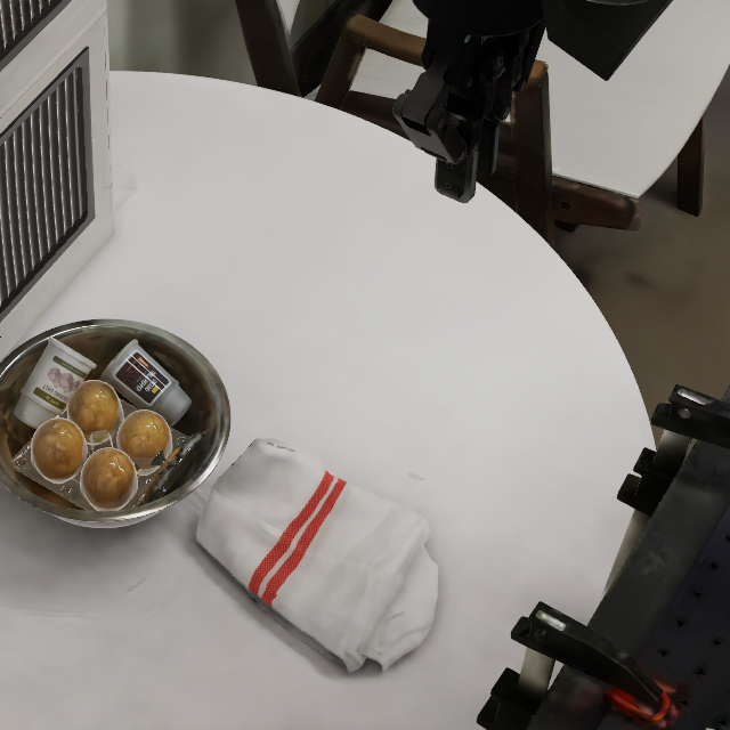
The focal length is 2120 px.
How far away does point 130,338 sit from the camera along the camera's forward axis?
175.1 centimetres

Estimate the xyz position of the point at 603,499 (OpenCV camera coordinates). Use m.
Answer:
(0.200, 0.112, 1.771)

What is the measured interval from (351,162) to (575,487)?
407mm

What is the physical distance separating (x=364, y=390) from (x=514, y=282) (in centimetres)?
18.9

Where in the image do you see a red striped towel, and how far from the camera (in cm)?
[358,594], 165.7 cm

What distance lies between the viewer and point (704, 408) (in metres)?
1.392

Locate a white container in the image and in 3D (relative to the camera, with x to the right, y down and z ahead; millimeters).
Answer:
[62, 365], at (-243, 0, 1702)

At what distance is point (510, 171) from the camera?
2.439m

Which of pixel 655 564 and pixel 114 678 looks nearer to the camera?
pixel 655 564

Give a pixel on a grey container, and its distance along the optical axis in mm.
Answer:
(156, 392), 1717 mm

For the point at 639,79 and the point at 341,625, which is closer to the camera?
the point at 341,625

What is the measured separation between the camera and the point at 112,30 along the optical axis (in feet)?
8.122

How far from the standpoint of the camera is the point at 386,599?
166.1cm

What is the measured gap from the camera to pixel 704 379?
2.810 metres

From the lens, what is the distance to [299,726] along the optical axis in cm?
161.9

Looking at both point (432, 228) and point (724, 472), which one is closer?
point (724, 472)

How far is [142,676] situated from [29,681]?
8.6cm

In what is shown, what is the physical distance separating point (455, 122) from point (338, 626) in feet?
2.813

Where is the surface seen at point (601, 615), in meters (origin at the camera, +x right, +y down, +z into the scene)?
(0.150, 0.158, 1.340)

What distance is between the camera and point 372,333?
1.862 meters
